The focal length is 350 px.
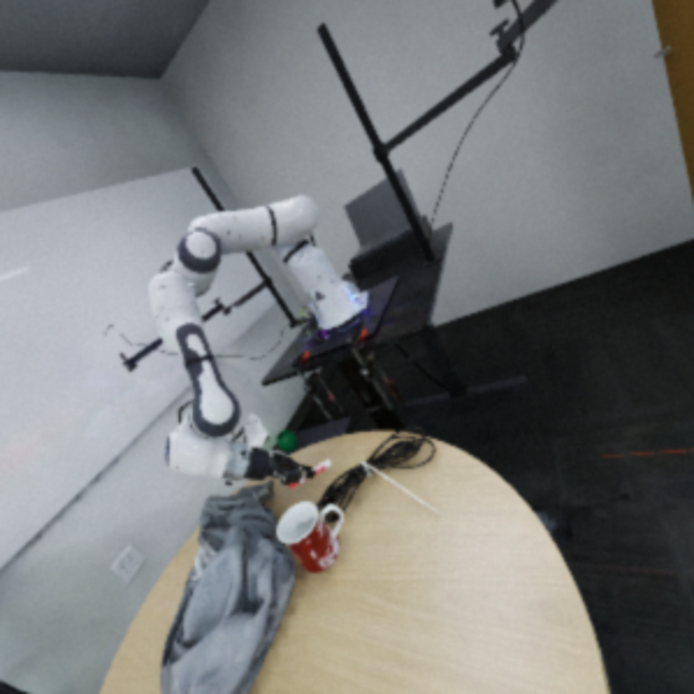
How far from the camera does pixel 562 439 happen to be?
1615 millimetres

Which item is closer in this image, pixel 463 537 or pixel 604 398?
pixel 463 537

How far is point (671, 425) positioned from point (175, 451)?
1702 mm

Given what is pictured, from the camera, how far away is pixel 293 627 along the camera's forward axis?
564 millimetres

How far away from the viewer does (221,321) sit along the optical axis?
2353 mm

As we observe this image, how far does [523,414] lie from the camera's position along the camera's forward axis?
183.3cm

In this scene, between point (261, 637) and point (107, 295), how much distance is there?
183.9cm

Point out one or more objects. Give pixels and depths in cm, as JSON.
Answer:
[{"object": "red mug", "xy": [291, 530], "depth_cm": 67.9}, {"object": "black coiled cable", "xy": [393, 453], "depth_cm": 79.9}]

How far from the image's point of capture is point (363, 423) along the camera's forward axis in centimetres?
238.5

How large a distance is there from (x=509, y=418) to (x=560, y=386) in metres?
0.287

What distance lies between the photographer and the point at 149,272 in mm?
1967

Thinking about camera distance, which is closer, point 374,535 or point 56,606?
point 374,535

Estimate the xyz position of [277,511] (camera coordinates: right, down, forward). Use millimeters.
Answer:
(-201, 428, 839)

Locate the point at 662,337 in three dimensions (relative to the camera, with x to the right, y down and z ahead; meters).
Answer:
(1.358, -0.019, 1.877)

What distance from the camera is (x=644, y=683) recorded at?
0.923 m

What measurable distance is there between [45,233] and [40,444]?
3.456ft

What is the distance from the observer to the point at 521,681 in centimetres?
41.8

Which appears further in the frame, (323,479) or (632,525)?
(632,525)
